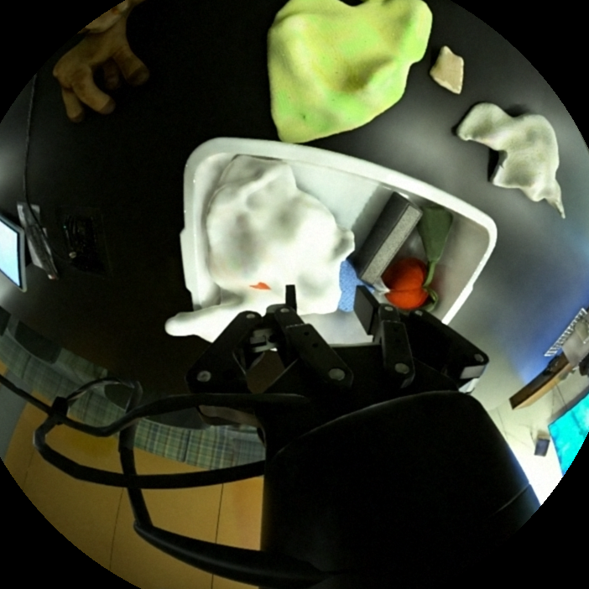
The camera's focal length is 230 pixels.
How far into the scene is pixel 249,315, counting from the camera, in inches?
=> The depth is 4.7 inches.
Please tell me the depth of the crumpled cloth at pixel 518,174 as seen from the camera. Report lengths in inches.
=> It's roughly 7.6 inches from the lens.
Which is nearer to the camera, would you say: the white plastic bag at pixel 282,245 or the dark grey block at pixel 384,229?
=> The closer one is the white plastic bag.
Tell me the distance from the camera to the brown plush animal at pixel 107,106. Report lengths in inches.
=> Looks like 6.2 inches.
Do you think pixel 476,234 or the yellow-green cloth at pixel 318,66 is closer to the camera?
=> Looks like the yellow-green cloth at pixel 318,66.
the depth at pixel 307,154, in inches?
=> That's 6.5 inches.
I'd like to know which is nearer the camera: pixel 293,52 or pixel 483,242.
=> Going with pixel 293,52.
